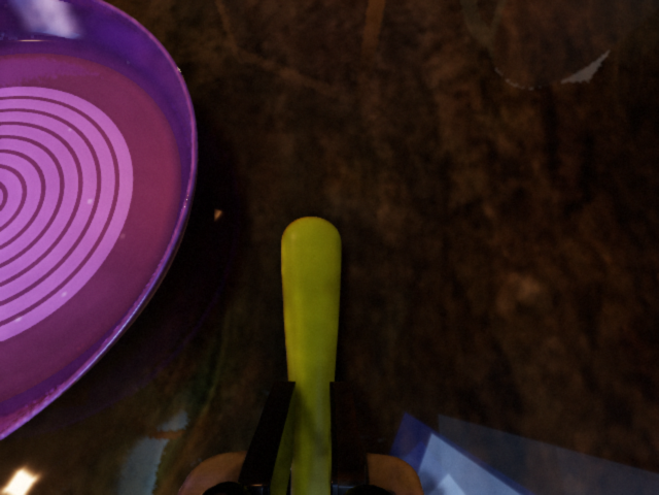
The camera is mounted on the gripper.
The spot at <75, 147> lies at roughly 117 mm from the camera.
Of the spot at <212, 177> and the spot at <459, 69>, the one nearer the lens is the spot at <212, 177>.
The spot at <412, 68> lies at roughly 141 mm from the camera.
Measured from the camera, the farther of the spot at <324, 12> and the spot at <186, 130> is the spot at <324, 12>.
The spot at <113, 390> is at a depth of 97 mm.
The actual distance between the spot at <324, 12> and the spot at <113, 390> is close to 198 mm.
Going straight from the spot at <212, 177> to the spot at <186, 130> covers 22 mm.
